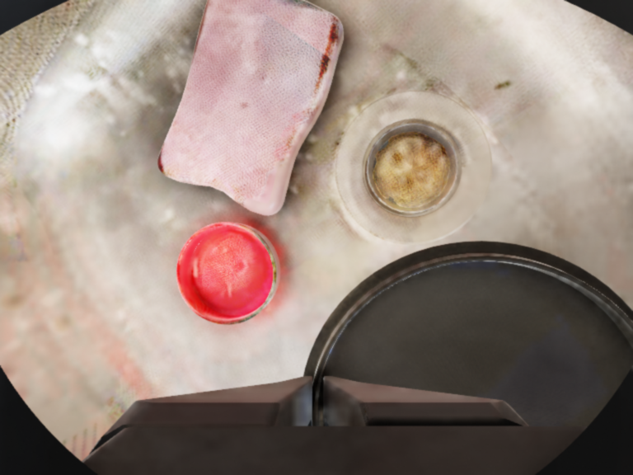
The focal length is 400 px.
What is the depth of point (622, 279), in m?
0.202
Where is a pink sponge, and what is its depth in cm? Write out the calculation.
Position in the image: (255, 54)
Opposite edges: (187, 77), (317, 118)
Span in pixels = √((317 - 187)² + (118 - 77)²) = 136 px
Real span ≈ 6.9 cm
Depth = focal length × real span / span in pixels = 400 × 6.9 / 136 = 20.3 cm
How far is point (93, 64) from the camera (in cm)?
22.1
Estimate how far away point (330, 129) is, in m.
0.223
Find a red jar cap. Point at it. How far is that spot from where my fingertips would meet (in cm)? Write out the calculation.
Where the fingertips would meet: pixel (317, 398), depth ≈ 11.9 cm
Red jar cap: pixel (234, 264), depth ≈ 22.9 cm
Ahead = object depth - fingertip depth = 22.9 - 11.9 = 11.0 cm
Right of the fingertips ≈ -4.7 cm
Down from the fingertips ≈ -3.2 cm
Total distance = √(ahead² + right² + down²) = √(11.0² + (-4.7)² + (-3.2)²) = 12.4 cm
